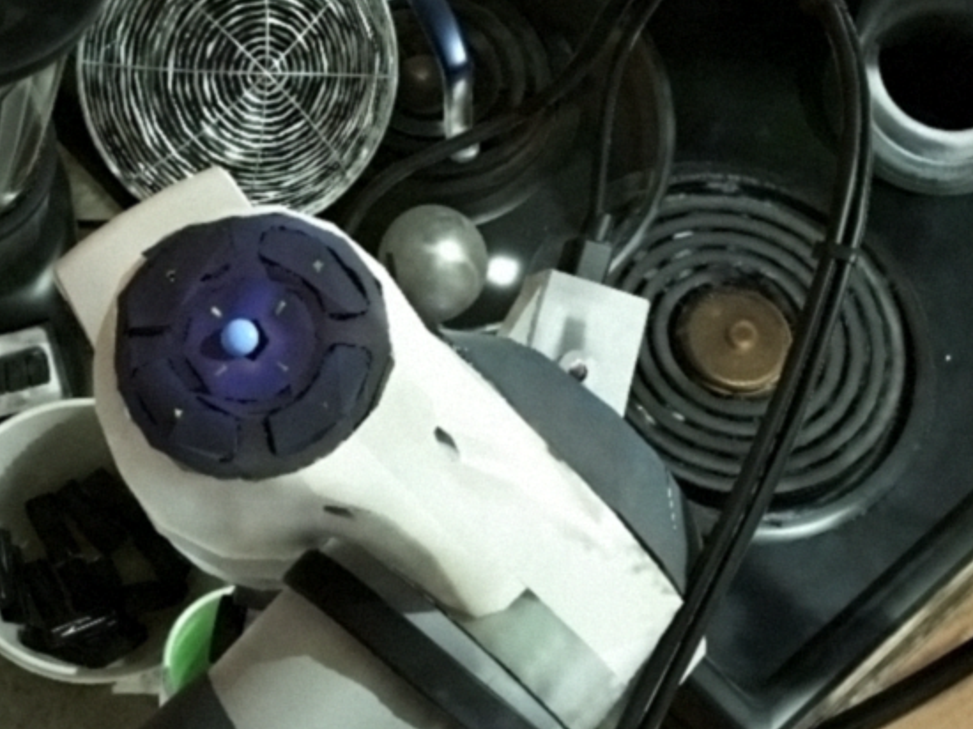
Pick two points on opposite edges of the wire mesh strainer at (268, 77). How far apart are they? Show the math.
Physical size ≈ 15.3 cm
Edge pixels: (77, 77), (398, 77)
Size in pixels = 398 − 77 = 321 px
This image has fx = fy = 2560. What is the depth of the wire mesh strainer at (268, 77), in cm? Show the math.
Depth = focal length × physical size ÷ size in pixels = 2560 × 15.3 ÷ 321 = 122.0 cm
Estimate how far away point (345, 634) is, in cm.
65.3
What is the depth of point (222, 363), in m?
0.626
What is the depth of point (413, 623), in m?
0.644
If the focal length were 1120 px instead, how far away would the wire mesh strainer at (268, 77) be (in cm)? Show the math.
Depth = focal length × physical size ÷ size in pixels = 1120 × 15.3 ÷ 321 = 53.4 cm
